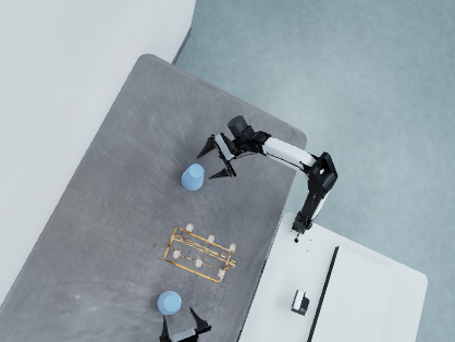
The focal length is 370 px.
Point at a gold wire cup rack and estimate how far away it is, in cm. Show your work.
Location: (233, 248)
Endpoints: (170, 239), (235, 266)
Apparent size = √((235 - 170)² + (266 - 239)²) = 70 px
Real size ≈ 23.6 cm
Depth = focal length · real size / apparent size = 370 · 23.6 / 70 = 124.7 cm
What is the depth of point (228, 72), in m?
2.42
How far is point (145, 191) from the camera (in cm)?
137.3
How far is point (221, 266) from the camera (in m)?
1.39
